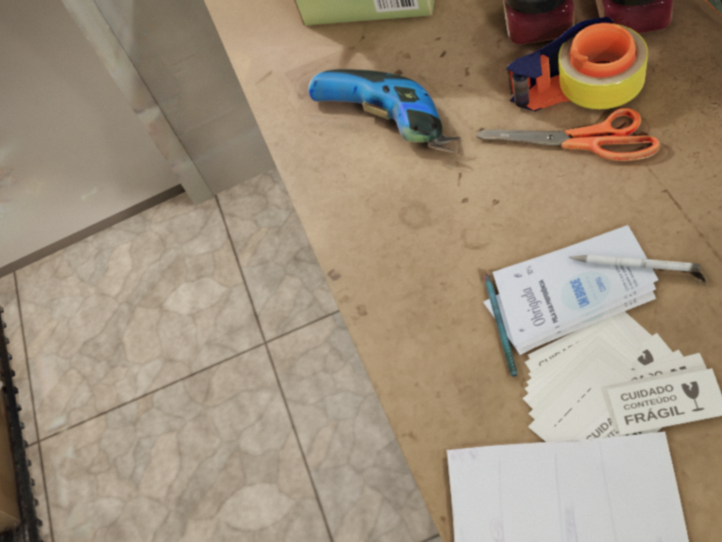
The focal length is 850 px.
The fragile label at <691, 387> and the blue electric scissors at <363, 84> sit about 54.0 cm from each other.
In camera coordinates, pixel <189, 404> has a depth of 204.5 cm.
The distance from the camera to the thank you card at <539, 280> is 91.6 cm.
